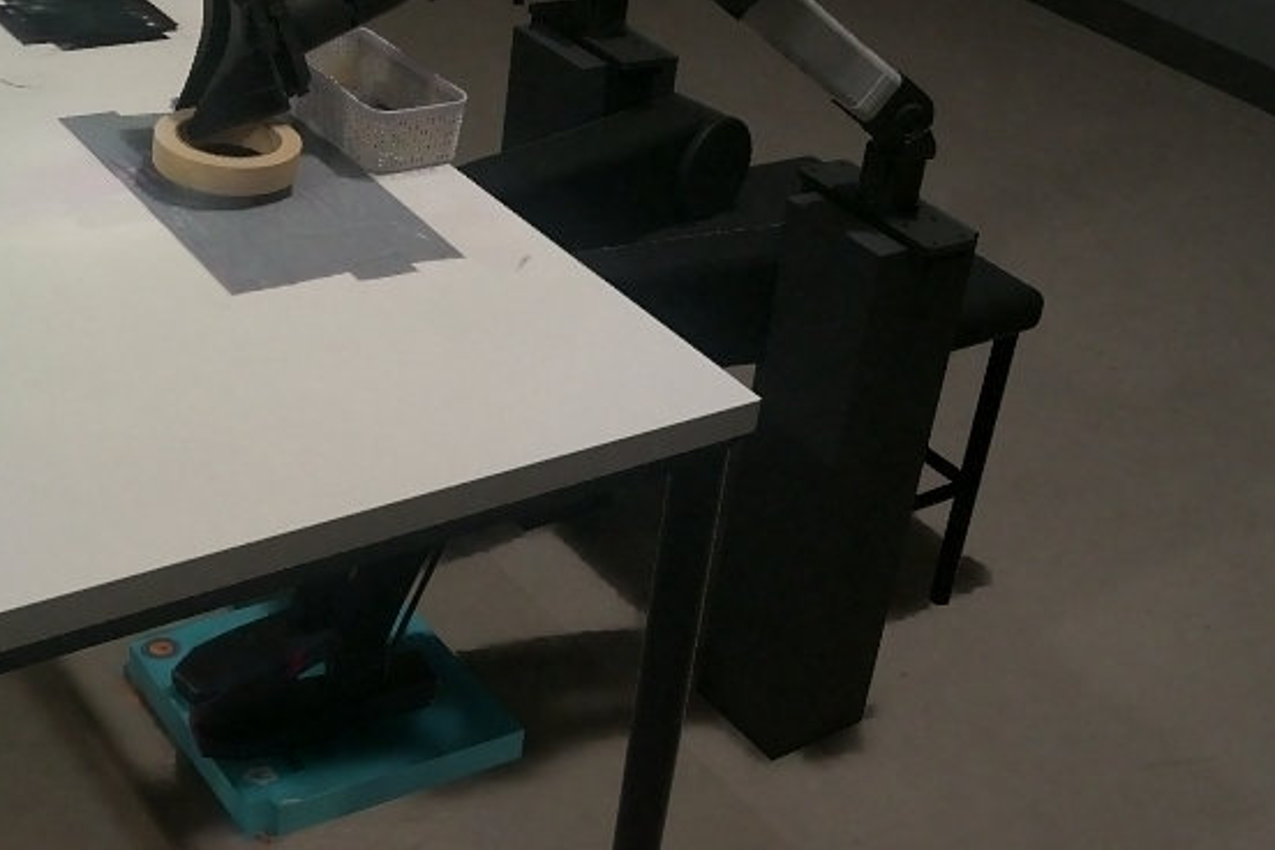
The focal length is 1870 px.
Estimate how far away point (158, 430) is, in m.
1.140
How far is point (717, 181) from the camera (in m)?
2.219
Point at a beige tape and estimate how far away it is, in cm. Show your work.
Position in the image: (280, 148)
Endpoints: (152, 145), (299, 162)
Span in pixels = sqrt((299 - 152)**2 + (162 - 145)**2) = 148 px
Actual span ~ 10.9 cm
Distance = focal length * actual span / span in pixels = 1870 * 10.9 / 148 = 137.7 cm
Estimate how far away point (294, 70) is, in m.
1.483
